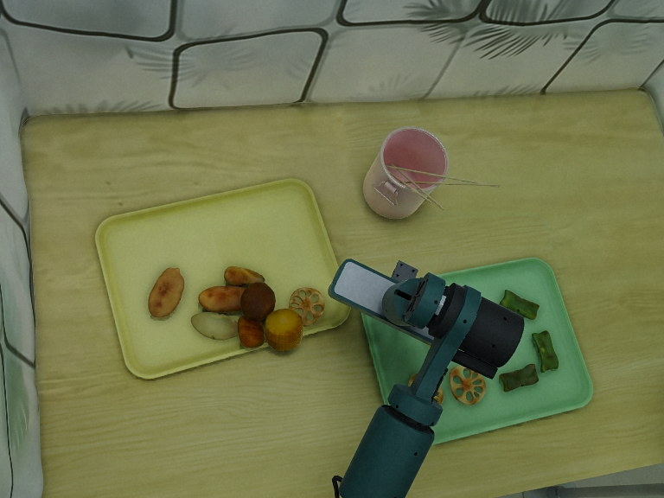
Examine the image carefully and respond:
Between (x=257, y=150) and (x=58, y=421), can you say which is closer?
(x=58, y=421)

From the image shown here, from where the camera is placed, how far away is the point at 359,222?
1040 mm

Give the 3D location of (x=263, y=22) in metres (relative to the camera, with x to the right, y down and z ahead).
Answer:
(-0.082, -0.271, 0.863)

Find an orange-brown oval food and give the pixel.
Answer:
(169,286)

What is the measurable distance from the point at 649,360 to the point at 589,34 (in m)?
0.483

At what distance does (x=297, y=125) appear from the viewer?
107.2 centimetres

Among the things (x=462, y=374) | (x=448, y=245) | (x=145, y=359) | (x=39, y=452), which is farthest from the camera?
(x=448, y=245)

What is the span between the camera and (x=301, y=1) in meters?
0.846

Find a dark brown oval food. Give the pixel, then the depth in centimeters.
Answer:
[253, 303], 92.6 centimeters

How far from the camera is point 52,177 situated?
3.182 feet

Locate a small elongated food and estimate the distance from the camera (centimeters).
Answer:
[229,275], 95.3 centimeters

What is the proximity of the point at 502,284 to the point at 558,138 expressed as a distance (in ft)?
0.911

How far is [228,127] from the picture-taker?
104.8 cm

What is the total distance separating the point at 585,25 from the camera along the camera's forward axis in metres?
1.022

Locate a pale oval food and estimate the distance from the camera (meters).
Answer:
(205, 323), 0.933 meters

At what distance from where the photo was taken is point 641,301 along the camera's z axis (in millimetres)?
1093

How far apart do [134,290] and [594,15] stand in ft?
2.389

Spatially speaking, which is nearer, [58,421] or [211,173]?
[58,421]

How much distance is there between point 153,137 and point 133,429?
1.312 ft

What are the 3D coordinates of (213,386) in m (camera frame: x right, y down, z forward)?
(-0.151, 0.176, 0.922)

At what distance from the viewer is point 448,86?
3.636ft
